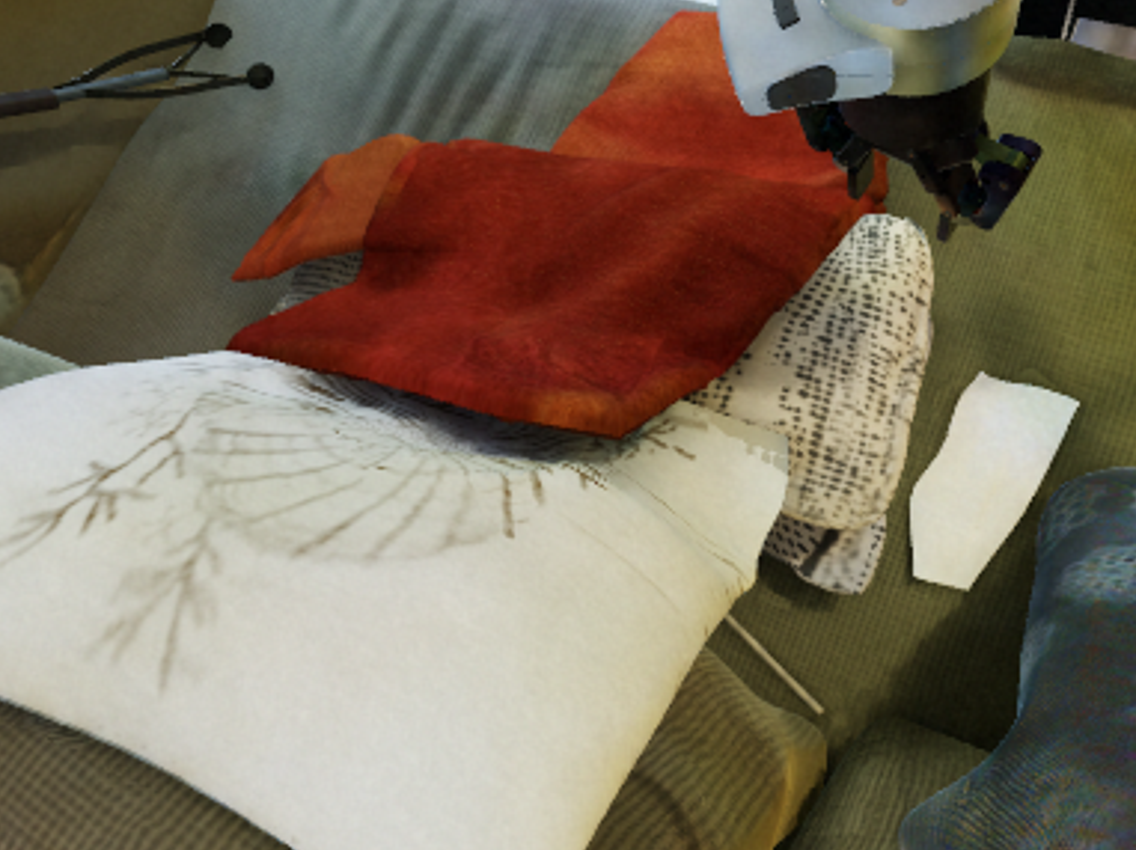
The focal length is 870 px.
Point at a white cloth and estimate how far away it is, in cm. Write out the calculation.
Pixel: (1024, 426)
Edge pixels: (928, 580), (1028, 386)
Span in pixels = √((1028 - 928)² + (580 - 386)²) = 218 px
True span ≈ 18.2 cm
Distance from the camera = focal length × true span / span in pixels = 870 × 18.2 / 218 = 72.6 cm
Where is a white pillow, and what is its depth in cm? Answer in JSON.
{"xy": [75, 533], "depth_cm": 37.5}
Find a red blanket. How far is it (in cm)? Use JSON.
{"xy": [504, 242], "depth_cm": 67.7}
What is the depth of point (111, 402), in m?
0.465
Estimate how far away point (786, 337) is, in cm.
64.2
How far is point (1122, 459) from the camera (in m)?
0.705
